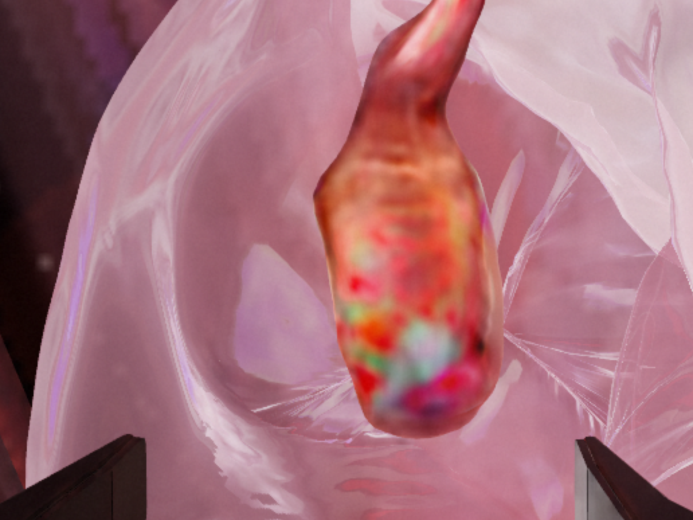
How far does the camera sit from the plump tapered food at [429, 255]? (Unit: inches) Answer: Approximately 10.8 in.
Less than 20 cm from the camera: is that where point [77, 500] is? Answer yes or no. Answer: Yes.
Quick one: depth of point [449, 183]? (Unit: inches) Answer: Approximately 10.8 in.
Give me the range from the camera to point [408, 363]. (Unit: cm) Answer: Approximately 28.8 cm.
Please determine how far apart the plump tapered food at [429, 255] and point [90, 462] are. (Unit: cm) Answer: Approximately 15.9 cm.
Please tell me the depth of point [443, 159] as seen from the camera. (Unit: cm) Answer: Approximately 27.5 cm.
